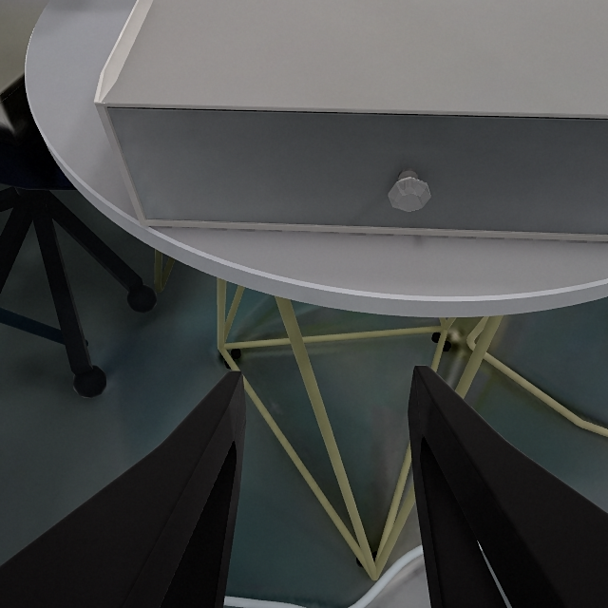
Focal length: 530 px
Q1. Is it the black office chair located at 25,164 or the point at 290,46 that's closer to the camera?
A1. point at 290,46

Q2. Need the farther of the point at 282,90 and the point at 381,228 from the camera.
A2. point at 381,228

Q3. Say which is nearer to the lens: the point at 434,529 or the point at 258,37.
A3. point at 434,529

Q4. Please tell me the depth of the point at 120,62 as seen from the camera. In m, please. Just the number.
A4. 0.217

Q5. Can you measure the point at 282,90 to the black office chair located at 25,164 (m)? Just the number.
A5. 0.581

Q6. How far back from the lens is the point at 400,71 (m)? Just the number.
A6. 0.212

